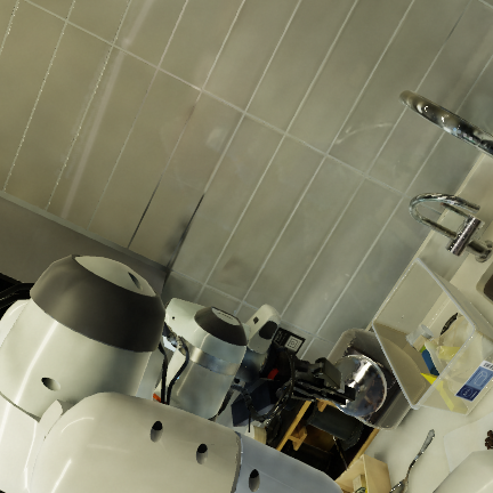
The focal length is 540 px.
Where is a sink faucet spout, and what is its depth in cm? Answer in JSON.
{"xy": [445, 122], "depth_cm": 90.9}
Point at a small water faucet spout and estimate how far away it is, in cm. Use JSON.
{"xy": [437, 227], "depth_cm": 116.6}
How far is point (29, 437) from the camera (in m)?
0.362
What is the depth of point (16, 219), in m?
1.159
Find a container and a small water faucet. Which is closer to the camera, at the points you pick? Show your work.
Container: at (467, 384), depth ≈ 98.4 cm
Small water faucet: at (467, 236), depth ≈ 116.1 cm
Depths: 98.4 < 116.1
Closer: container
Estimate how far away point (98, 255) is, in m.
1.195
